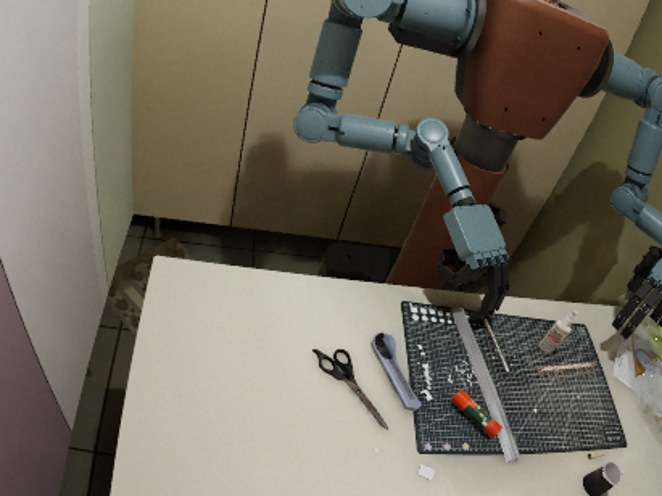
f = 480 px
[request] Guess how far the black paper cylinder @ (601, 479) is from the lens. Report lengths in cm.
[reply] 63.4
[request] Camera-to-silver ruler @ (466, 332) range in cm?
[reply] 85.1
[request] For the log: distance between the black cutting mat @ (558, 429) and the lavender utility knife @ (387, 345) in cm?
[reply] 35.0
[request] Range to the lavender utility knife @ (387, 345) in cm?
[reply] 78.2
